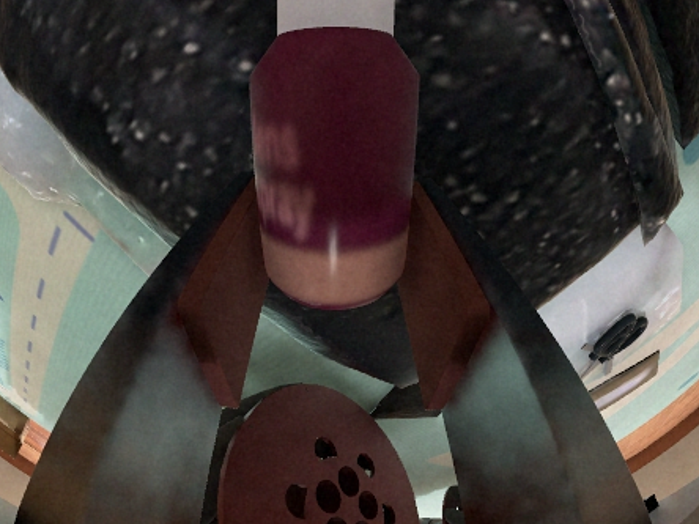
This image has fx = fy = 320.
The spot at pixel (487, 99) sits 8.1 centimeters from the camera.
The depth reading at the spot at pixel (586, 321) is 21.7 centimeters.
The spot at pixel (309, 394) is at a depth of 18.5 centimeters.
